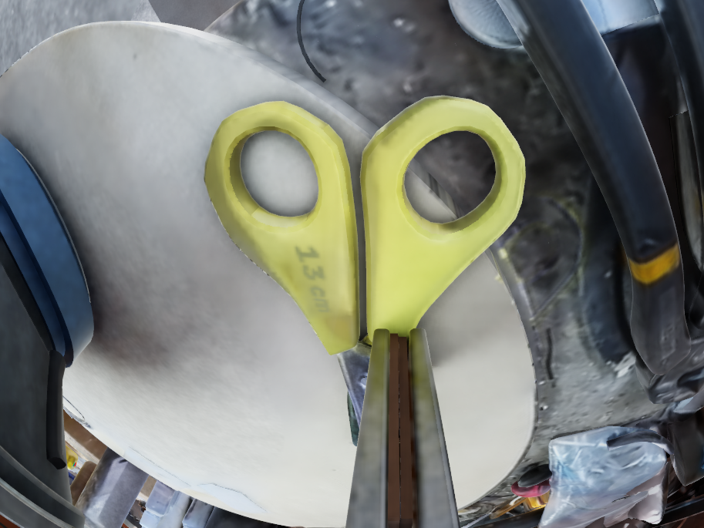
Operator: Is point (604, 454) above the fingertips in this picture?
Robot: No.
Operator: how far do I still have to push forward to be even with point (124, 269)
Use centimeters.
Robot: 1.2 cm.
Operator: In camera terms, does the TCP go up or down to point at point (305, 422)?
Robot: Down.
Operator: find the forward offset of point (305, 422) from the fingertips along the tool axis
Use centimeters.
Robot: 0.9 cm.
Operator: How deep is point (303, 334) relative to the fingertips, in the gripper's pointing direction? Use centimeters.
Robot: 0.9 cm.
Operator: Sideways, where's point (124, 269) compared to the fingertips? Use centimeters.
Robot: Left: 9.2 cm.
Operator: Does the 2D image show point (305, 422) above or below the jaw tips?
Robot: Below.
